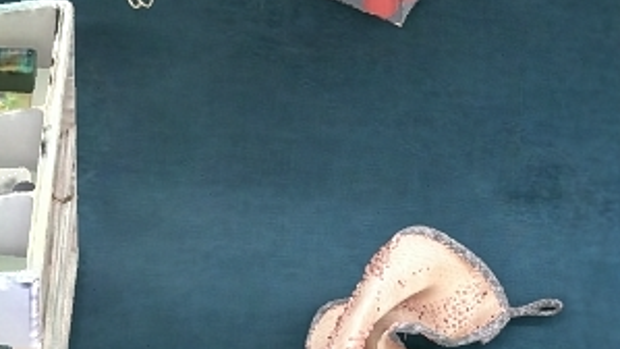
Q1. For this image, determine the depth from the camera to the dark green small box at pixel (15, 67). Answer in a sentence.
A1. In camera coordinates, the dark green small box at pixel (15, 67) has a depth of 2.31 metres.

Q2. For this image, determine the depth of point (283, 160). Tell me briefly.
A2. In camera coordinates, point (283, 160) has a depth of 2.55 metres.

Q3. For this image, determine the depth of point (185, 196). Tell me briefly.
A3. In camera coordinates, point (185, 196) has a depth of 2.53 metres.

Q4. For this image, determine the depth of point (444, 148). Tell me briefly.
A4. In camera coordinates, point (444, 148) has a depth of 2.57 metres.

